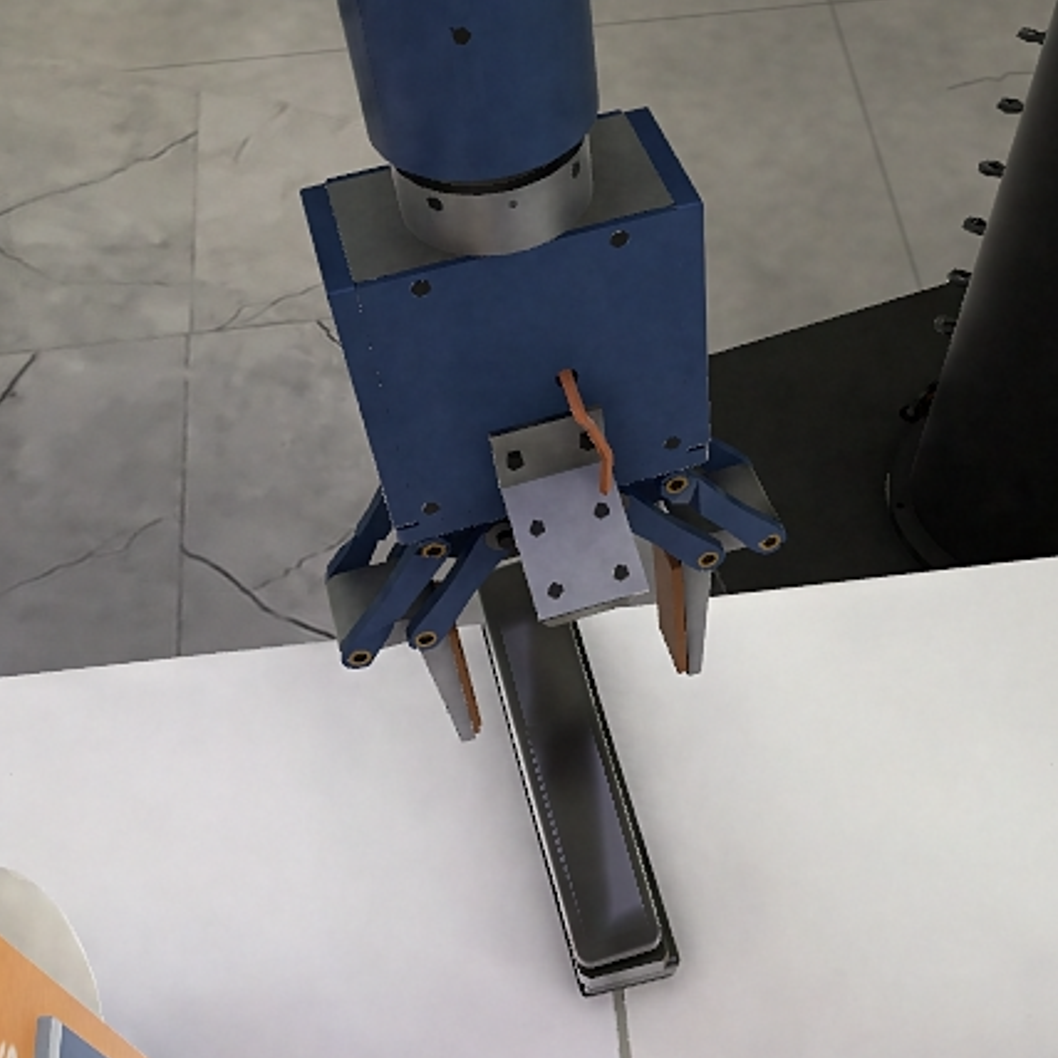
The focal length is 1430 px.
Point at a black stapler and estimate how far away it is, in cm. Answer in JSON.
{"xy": [610, 913], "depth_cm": 47.9}
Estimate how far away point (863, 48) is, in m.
1.988
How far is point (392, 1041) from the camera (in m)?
0.500
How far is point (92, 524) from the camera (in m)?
1.600
